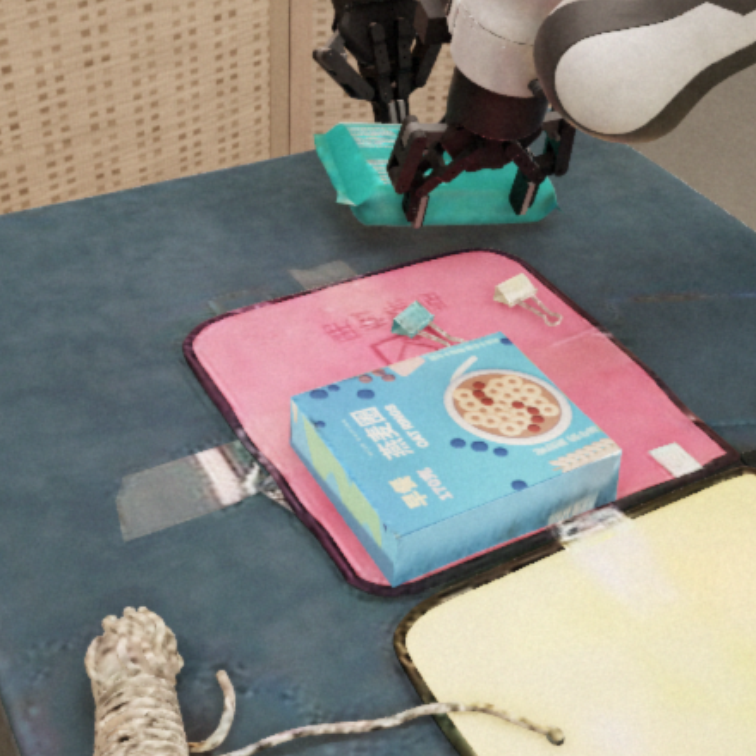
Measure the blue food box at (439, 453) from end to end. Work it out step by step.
Actual span ≈ 17.0 cm
Edge pixels: (328, 497), (572, 402)
Apparent span = sqrt((572 - 328)^2 + (497 - 402)^2) = 262 px
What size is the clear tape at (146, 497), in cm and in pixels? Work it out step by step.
Actual span ≈ 9.3 cm
Edge pixels: (117, 512), (256, 463)
Apparent span = sqrt((256 - 117)^2 + (512 - 463)^2) = 147 px
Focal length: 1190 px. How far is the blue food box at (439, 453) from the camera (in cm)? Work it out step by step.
Distance from the camera = focal length * actual span / apparent span = 1190 * 17.0 / 262 = 77.2 cm
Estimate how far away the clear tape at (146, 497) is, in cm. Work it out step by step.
Distance from the camera = focal length * actual span / apparent span = 1190 * 9.3 / 147 = 75.3 cm
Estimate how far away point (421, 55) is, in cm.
104.5
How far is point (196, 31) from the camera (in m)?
1.458
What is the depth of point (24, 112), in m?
1.329
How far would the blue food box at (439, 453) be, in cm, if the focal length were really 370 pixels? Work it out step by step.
Distance from the camera = focal length * actual span / apparent span = 370 * 17.0 / 262 = 24.0 cm
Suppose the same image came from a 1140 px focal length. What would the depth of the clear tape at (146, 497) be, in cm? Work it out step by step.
Distance from the camera = focal length * actual span / apparent span = 1140 * 9.3 / 147 = 72.1 cm
